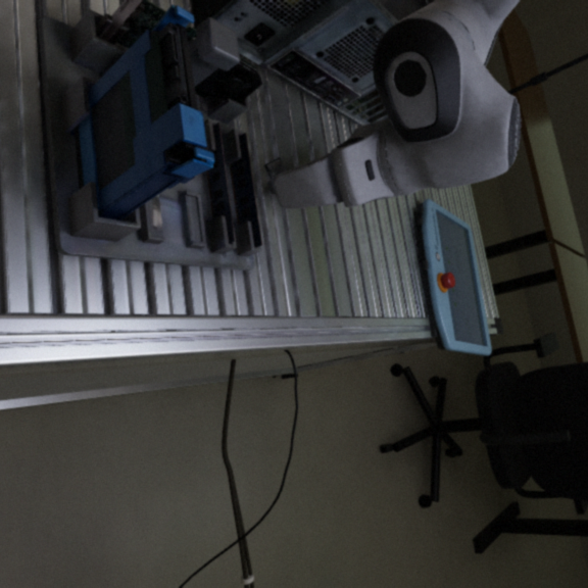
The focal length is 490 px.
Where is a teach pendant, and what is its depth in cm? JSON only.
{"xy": [451, 320], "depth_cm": 90.6}
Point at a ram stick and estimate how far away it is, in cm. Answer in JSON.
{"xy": [242, 178], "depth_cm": 55.5}
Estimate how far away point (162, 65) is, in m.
0.344
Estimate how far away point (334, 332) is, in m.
0.687
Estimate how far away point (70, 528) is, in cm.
106.8
